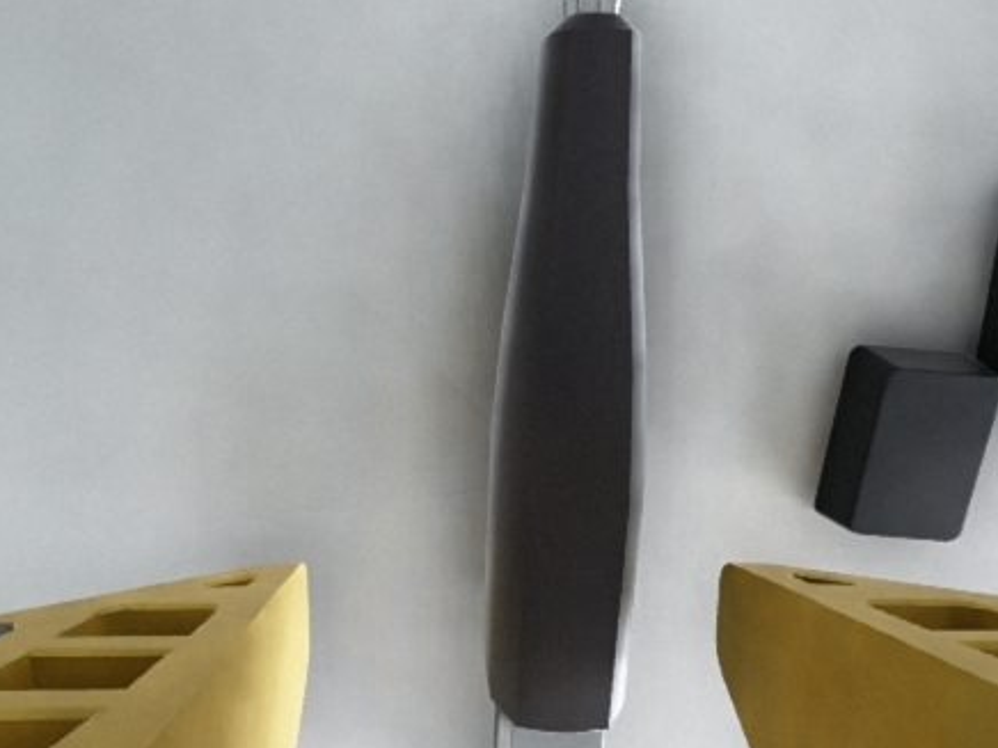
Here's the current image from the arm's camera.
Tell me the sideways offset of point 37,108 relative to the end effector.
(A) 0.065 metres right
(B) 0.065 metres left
(B)
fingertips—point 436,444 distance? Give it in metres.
0.024 metres
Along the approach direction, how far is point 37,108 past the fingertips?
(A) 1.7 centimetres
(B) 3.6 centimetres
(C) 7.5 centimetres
(A)
